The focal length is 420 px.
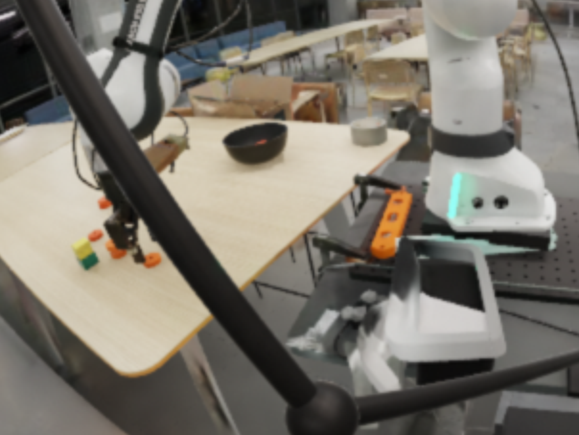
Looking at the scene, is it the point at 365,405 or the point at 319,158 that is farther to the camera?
the point at 319,158

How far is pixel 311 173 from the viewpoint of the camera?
0.948 metres

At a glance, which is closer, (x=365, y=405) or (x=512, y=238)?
(x=365, y=405)

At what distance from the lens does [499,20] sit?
400 mm

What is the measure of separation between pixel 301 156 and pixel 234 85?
824mm

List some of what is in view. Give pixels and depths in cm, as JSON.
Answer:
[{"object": "orange bar", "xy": [393, 211], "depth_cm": 72.0}, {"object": "black bowl", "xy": [255, 154], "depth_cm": 99.9}]

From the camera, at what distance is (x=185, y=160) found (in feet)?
3.901

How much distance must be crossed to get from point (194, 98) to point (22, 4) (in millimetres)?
1480

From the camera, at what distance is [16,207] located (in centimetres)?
118.1

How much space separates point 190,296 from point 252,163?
46.9cm

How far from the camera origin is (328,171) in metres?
0.941

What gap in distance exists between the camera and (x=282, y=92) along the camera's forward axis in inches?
62.09

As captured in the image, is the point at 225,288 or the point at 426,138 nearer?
the point at 225,288

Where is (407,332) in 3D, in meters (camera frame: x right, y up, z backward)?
(0.119, -0.118, -0.405)

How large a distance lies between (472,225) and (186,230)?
1.759ft

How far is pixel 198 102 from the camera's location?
153.6 cm

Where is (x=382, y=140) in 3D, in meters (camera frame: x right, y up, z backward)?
(0.232, 0.195, -1.030)

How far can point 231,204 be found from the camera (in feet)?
2.908
